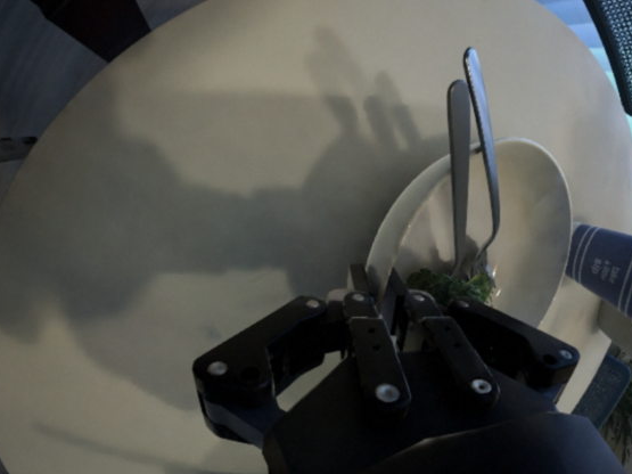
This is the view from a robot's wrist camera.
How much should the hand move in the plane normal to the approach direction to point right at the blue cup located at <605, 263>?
The gripper should go 9.8 inches to the right and 0.6 inches down.
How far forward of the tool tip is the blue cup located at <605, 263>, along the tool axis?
1.8 inches forward.
